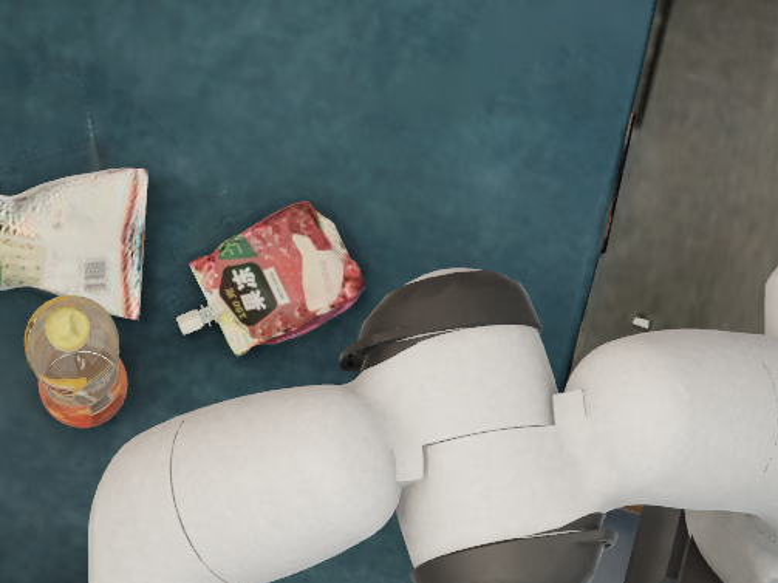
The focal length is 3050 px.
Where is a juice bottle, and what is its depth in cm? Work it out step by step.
Pixel: (67, 385)
Edges: (34, 372), (119, 351)
Span in pixels = √((119 - 34)² + (372 - 351)²) = 88 px
True span ≈ 6.1 cm
Distance = focal length × true span / span in pixels = 3050 × 6.1 / 88 = 211.4 cm
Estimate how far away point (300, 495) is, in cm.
172.3
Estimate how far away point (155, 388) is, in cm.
233.3
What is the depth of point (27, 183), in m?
2.361
